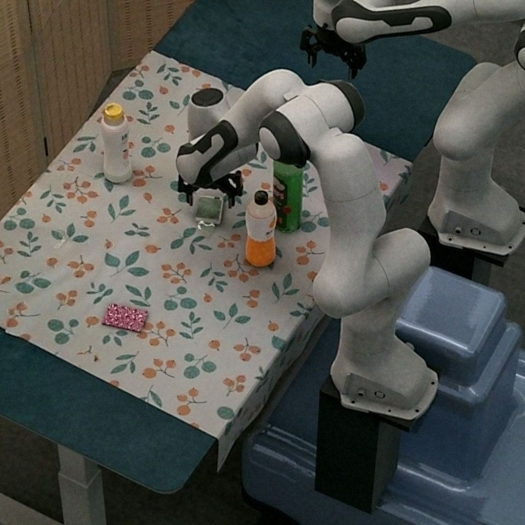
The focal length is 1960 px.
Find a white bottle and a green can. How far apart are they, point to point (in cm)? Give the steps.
White bottle: at (122, 172), depth ~ 444.1 cm
Green can: at (290, 196), depth ~ 428.4 cm
Offset in the image plane ~ 38.4 cm
Depth offset = 444.1 - 428.4 = 15.7 cm
Straight-line distance = sqrt(offset in the image plane**2 + depth offset**2) = sqrt(38.4**2 + 15.7**2) = 41.5 cm
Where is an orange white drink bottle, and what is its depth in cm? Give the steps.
Pixel: (262, 237)
Opposite edges: (247, 232), (273, 232)
Span in pixels = 273 - 247 = 26 px
Actual span ~ 5.6 cm
Distance = focal length * actual span / span in pixels = 1960 * 5.6 / 26 = 422.2 cm
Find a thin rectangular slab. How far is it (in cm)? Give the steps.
Pixel: (135, 317)
Opposite edges: (106, 312), (144, 321)
Span in pixels = sqrt((144 - 106)**2 + (321 - 312)**2) = 39 px
Actual span ~ 8.6 cm
Distance = focal length * actual span / span in pixels = 1960 * 8.6 / 39 = 432.2 cm
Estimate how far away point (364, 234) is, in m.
3.752
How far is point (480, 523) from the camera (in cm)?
436.4
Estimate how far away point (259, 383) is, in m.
4.115
